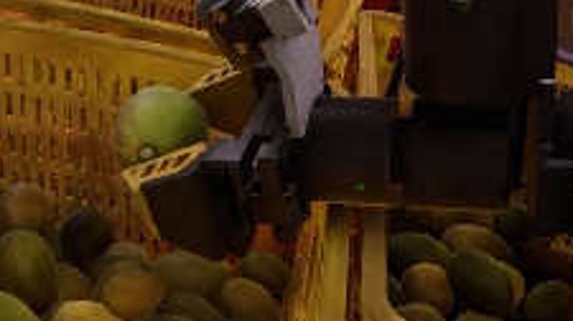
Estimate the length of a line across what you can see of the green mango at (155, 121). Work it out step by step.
Real span ≈ 5.3 cm
Edges: (112, 136), (200, 107)
Span in pixels = √((200 − 112)² + (136 − 107)²) = 93 px
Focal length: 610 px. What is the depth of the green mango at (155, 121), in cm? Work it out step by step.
Distance from the camera = focal length × real span / span in pixels = 610 × 5.3 / 93 = 34.8 cm
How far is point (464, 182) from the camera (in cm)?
27.0
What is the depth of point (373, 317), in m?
0.27
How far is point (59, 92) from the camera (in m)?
0.53
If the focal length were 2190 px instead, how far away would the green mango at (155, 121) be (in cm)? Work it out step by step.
Distance from the camera = focal length × real span / span in pixels = 2190 × 5.3 / 93 = 124.8 cm
